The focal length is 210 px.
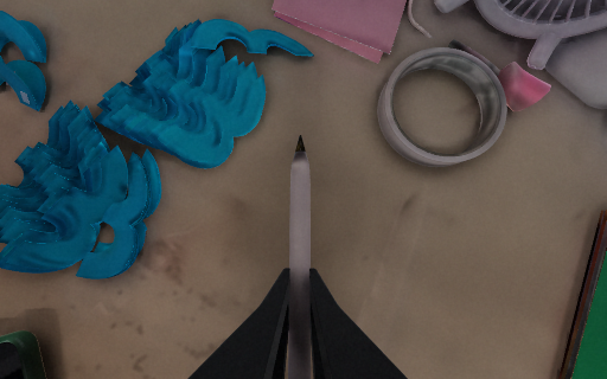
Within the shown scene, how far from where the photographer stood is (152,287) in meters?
0.16

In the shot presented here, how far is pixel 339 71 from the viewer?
0.18 metres

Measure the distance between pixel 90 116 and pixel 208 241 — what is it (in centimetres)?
13.2

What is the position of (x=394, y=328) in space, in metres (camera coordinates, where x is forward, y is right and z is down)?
(0.155, 0.066, 0.102)

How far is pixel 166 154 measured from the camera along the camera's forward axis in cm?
17.2

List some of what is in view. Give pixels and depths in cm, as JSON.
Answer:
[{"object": "white pen", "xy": [299, 213], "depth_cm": 10.4}, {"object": "tape roll", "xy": [497, 117], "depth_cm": 15.9}]

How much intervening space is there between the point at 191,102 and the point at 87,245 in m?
0.13

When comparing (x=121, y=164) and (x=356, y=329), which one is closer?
(x=356, y=329)

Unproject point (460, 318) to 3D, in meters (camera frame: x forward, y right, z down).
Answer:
(0.156, 0.116, 0.095)

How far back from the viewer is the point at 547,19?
164 mm

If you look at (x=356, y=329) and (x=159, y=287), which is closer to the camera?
(x=356, y=329)

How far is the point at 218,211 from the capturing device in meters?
0.17

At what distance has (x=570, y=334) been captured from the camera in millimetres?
153

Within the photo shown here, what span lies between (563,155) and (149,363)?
0.36 metres

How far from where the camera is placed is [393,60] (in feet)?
0.61

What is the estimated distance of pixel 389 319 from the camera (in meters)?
0.15

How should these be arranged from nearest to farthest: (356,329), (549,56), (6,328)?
(356,329)
(6,328)
(549,56)

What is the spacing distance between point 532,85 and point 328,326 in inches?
8.94
